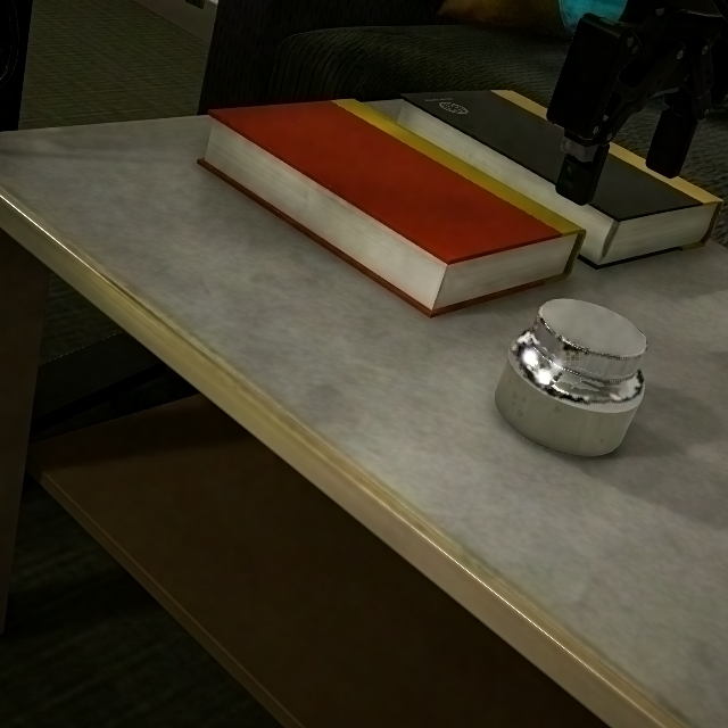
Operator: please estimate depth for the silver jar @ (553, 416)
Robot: 64.6 cm
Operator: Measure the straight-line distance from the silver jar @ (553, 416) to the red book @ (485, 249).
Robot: 16.3 cm
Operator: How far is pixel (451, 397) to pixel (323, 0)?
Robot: 93.2 cm
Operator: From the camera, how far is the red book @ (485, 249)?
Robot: 77.0 cm
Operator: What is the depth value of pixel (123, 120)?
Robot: 215.2 cm
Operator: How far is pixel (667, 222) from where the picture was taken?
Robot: 94.5 cm
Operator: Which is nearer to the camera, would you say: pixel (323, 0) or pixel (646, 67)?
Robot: pixel (646, 67)
